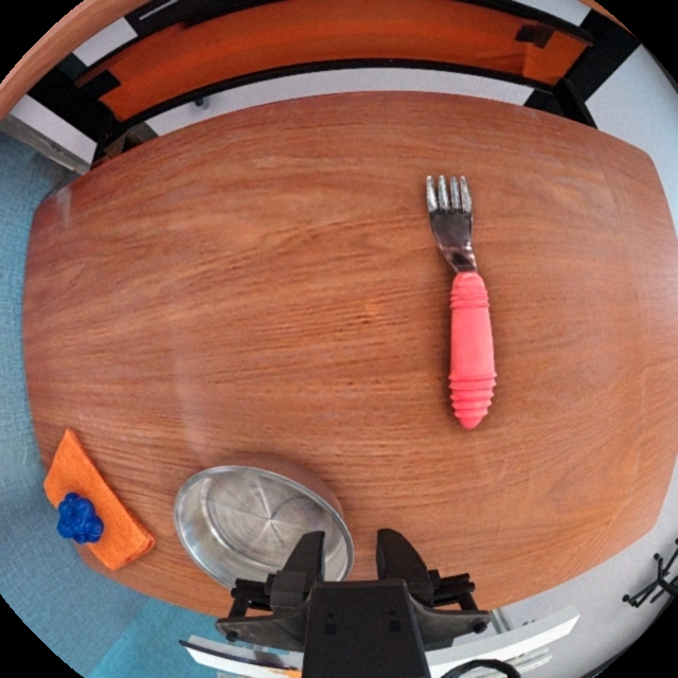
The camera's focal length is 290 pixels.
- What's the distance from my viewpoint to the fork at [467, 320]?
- approximately 126 mm
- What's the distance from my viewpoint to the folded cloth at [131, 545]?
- approximately 145 mm
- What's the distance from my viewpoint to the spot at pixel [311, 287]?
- approximately 145 mm
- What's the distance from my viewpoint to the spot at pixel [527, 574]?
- approximately 140 mm
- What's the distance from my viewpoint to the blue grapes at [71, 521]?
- approximately 123 mm
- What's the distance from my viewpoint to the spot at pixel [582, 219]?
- approximately 135 mm
